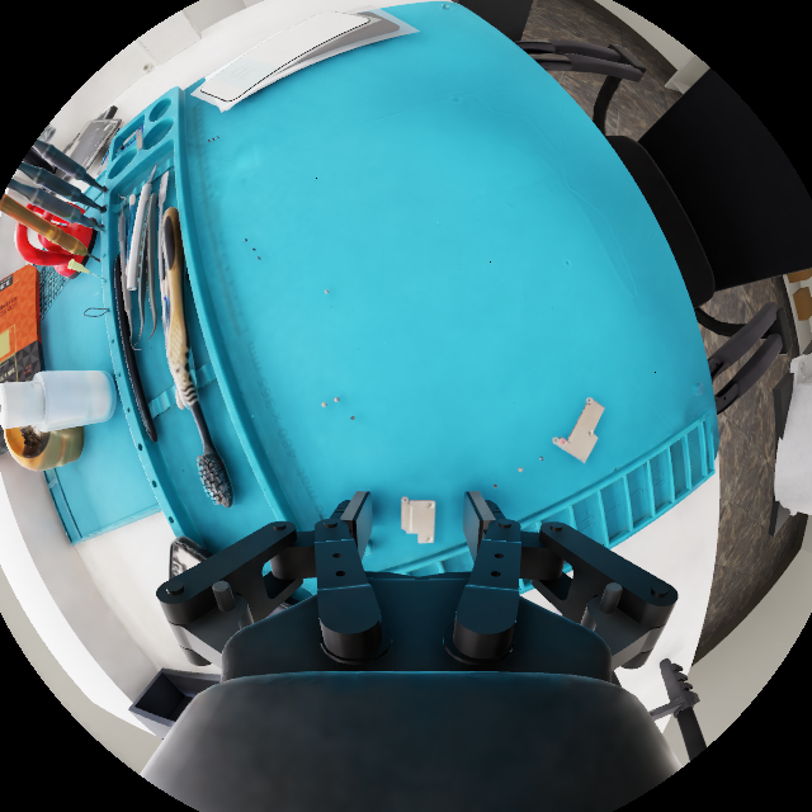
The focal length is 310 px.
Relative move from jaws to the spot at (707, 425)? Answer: right by 7.8 inches, up by 1.5 inches and forward by 0.3 inches
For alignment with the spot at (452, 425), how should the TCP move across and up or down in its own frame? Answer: right by 0.6 inches and up by 1.7 inches
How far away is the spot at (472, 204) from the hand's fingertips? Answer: 6.3 inches
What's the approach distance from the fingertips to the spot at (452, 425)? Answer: 0.3 inches
